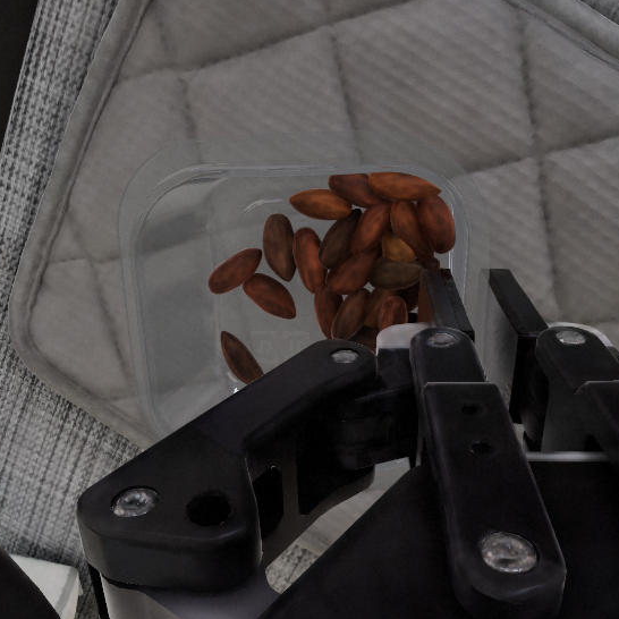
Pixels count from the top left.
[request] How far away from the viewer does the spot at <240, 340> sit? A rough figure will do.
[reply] 0.20 m
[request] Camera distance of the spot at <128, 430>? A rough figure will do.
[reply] 0.26 m
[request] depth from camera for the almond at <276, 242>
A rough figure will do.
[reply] 0.18 m
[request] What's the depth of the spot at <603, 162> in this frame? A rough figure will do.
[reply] 0.20 m
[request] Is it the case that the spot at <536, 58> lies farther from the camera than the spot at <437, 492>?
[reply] Yes
